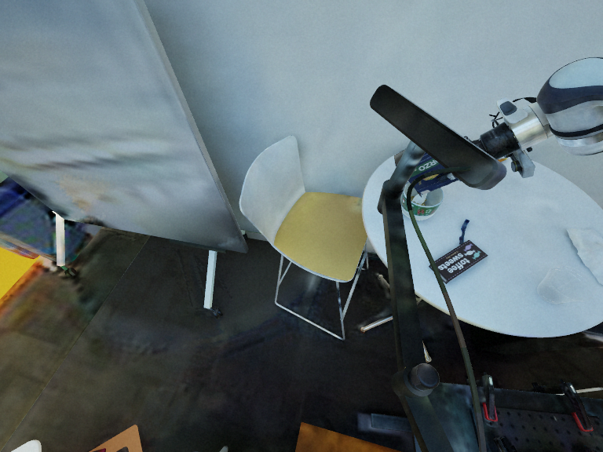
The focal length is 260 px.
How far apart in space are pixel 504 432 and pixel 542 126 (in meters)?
0.731

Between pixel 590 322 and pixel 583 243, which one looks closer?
pixel 590 322

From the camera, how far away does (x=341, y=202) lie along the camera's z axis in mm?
1286

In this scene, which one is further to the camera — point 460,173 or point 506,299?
point 506,299

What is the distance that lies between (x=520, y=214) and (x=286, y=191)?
2.965ft

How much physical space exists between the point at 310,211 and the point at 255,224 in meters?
0.365

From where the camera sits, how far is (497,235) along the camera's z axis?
789 mm

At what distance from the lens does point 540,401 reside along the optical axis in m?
0.676

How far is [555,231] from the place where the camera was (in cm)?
78.5

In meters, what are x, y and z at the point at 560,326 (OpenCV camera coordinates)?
(0.636, 0.247, 0.627)

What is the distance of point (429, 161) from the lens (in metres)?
0.669

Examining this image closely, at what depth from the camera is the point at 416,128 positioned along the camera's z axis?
11.21 inches

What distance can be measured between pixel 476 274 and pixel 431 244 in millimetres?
140

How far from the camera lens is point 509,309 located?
0.658m

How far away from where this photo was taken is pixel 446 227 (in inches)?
32.21

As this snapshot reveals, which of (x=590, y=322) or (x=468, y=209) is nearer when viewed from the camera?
(x=590, y=322)

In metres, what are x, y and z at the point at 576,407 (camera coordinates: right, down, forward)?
(0.688, 0.455, 0.640)
